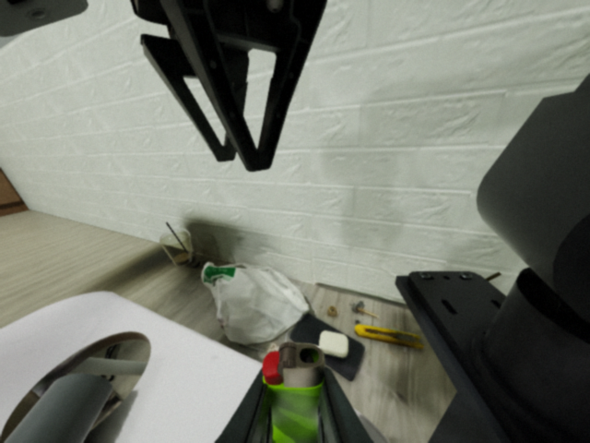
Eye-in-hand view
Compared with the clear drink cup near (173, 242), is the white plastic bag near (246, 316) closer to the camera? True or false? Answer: true
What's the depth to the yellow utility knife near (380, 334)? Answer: approximately 418 mm
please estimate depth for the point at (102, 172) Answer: approximately 801 mm
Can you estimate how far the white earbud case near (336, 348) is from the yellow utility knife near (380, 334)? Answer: approximately 112 mm
